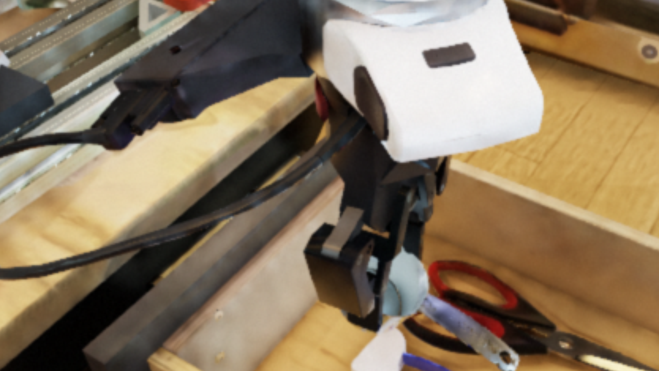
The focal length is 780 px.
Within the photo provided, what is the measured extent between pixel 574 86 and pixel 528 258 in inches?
52.28

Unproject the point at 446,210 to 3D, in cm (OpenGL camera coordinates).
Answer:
(9.8, -2.1, -64.9)

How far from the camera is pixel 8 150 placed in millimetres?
345

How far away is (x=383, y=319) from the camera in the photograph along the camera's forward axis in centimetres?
46.5

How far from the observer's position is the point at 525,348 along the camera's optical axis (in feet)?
1.868

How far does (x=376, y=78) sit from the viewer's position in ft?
0.972

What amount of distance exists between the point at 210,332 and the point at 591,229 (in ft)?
0.915

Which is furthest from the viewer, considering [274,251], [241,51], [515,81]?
[274,251]

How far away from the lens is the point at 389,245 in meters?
0.414

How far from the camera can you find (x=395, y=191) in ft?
1.318

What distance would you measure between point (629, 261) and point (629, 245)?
1.6 cm

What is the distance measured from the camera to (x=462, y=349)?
572 millimetres

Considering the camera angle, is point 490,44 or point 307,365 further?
point 307,365

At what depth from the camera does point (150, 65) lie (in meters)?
0.357

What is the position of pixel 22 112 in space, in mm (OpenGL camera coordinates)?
(-195, 47, -534)

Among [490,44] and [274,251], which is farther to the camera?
[274,251]

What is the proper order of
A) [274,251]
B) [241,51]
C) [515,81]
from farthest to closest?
[274,251], [241,51], [515,81]

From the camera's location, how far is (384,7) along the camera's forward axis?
302 millimetres

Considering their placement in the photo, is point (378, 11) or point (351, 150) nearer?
point (378, 11)

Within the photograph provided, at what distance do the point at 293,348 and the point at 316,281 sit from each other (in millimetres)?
219

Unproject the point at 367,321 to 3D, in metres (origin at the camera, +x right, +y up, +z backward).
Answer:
(0.023, -0.079, -0.460)

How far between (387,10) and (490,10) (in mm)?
47

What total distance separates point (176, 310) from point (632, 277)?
0.326m
